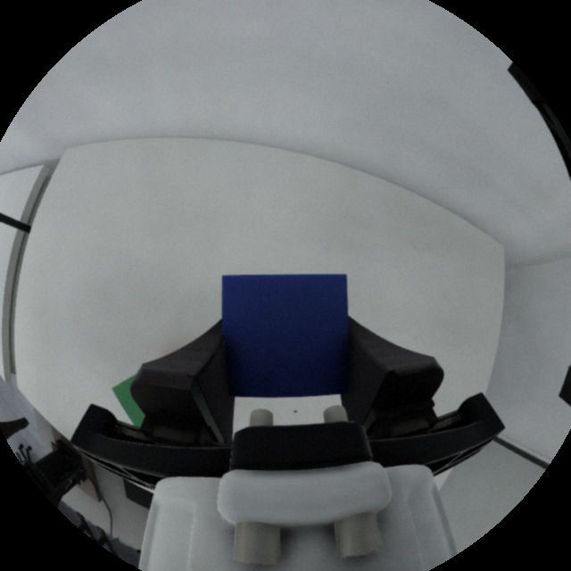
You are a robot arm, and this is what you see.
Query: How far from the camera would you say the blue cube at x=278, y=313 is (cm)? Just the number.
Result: 8.4
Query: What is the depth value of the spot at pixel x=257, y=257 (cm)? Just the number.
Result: 25.8
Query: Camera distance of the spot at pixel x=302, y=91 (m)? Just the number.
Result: 0.167
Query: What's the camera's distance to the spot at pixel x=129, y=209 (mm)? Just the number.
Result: 255
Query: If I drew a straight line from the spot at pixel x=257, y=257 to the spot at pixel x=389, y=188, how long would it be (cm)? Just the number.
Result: 21.7
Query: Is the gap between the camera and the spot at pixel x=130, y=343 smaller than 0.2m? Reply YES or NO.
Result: NO
